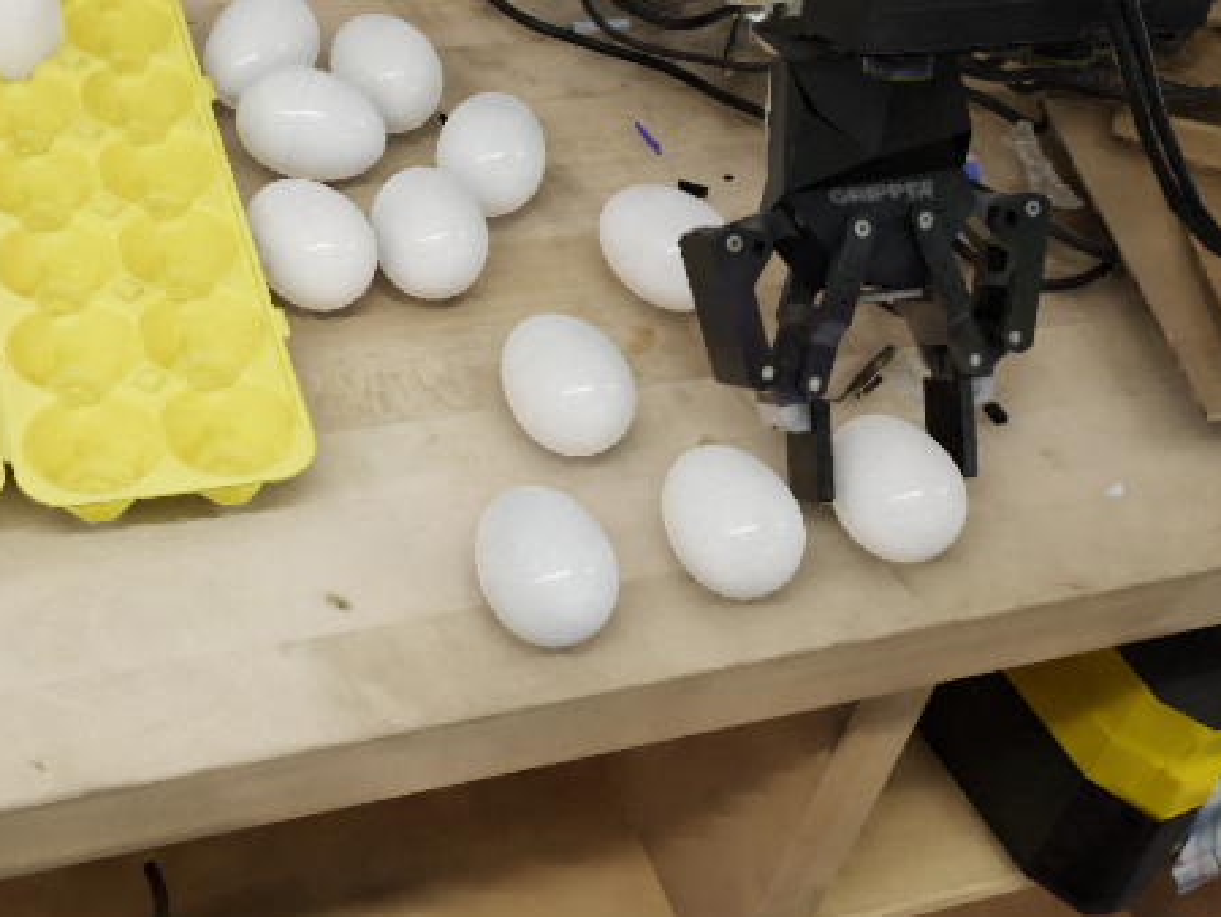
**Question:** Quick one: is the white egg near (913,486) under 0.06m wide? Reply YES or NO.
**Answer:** YES

